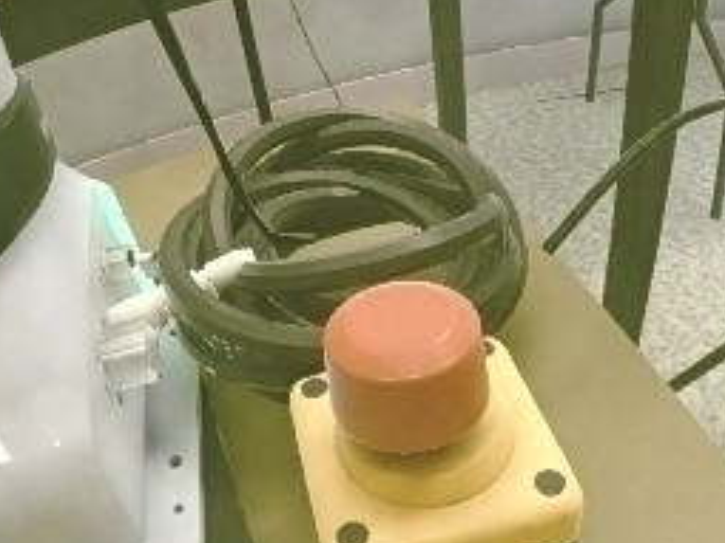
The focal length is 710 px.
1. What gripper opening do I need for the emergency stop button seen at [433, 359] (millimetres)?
Roughly 40 mm
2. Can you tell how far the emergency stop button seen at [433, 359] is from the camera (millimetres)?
Roughly 165 mm
